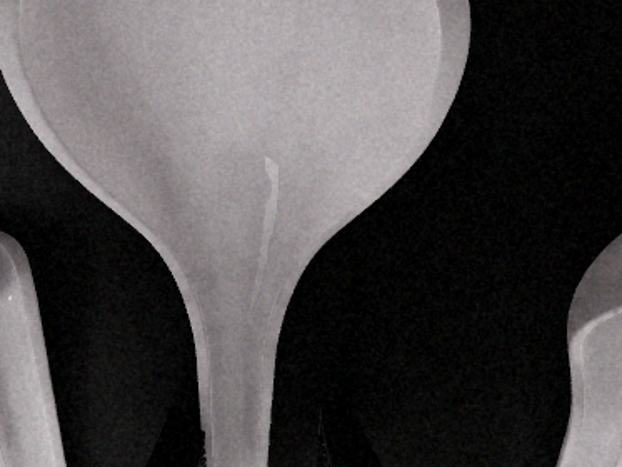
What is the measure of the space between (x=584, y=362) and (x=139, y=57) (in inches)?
3.89

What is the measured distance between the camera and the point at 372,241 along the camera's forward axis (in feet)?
0.366

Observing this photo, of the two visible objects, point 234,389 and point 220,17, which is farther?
point 234,389

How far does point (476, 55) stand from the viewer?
8.9 centimetres

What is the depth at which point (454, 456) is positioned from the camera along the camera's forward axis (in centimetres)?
16.7

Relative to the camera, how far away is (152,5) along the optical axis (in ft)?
0.216

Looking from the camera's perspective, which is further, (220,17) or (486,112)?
(486,112)

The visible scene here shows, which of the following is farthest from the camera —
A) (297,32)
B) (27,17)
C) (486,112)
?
(486,112)

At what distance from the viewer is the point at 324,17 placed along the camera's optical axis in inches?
2.68

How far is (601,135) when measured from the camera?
0.100 metres

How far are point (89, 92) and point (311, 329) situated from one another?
7.0cm

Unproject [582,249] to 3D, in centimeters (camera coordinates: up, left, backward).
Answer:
(-0.3, -4.3, -11.7)

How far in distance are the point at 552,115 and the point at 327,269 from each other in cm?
4.1

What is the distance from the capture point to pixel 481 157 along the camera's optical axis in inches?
3.96

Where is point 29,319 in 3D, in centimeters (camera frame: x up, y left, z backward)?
(-1.3, 4.2, -10.0)

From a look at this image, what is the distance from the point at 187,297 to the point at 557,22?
0.207 ft

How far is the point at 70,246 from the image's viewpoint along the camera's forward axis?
0.351ft
